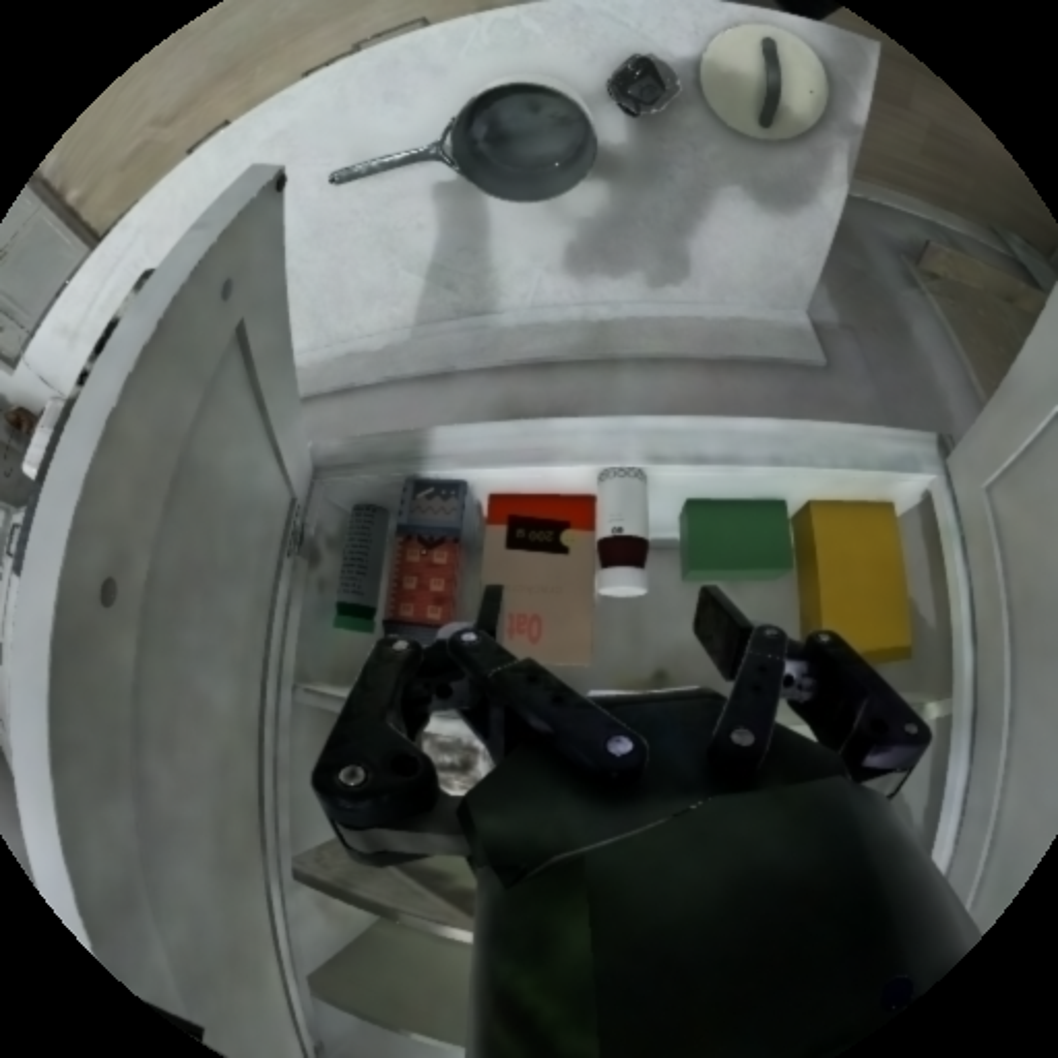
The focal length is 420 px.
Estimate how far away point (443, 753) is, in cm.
35.7
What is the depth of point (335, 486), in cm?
46.4
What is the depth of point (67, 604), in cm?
6.4
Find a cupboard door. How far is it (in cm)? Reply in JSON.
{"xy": [213, 393], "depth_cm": 15.7}
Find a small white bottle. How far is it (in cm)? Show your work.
Pixel: (633, 548)
Opposite edges: (597, 517), (648, 517)
Apparent size = 648 - 597 = 51 px
True size ≈ 4.6 cm
Depth = focal length × true size / apparent size = 420 × 4.6 / 51 = 37.9 cm
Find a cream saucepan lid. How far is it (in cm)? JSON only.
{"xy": [753, 112], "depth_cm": 33.1}
